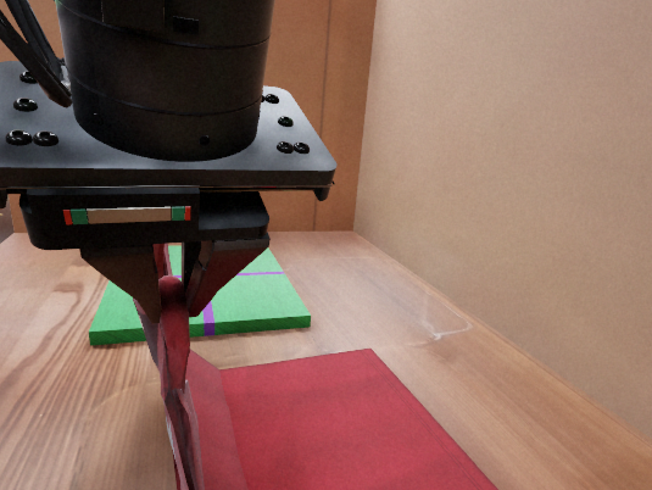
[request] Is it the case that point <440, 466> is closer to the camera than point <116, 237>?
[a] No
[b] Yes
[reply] a
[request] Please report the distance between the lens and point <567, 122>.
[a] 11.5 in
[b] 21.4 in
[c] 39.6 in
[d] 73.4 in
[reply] b
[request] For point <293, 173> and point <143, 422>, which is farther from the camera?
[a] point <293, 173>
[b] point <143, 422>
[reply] b
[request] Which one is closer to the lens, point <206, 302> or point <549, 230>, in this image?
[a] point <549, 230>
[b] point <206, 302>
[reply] b
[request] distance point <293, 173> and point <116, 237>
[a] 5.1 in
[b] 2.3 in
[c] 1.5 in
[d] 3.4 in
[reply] b
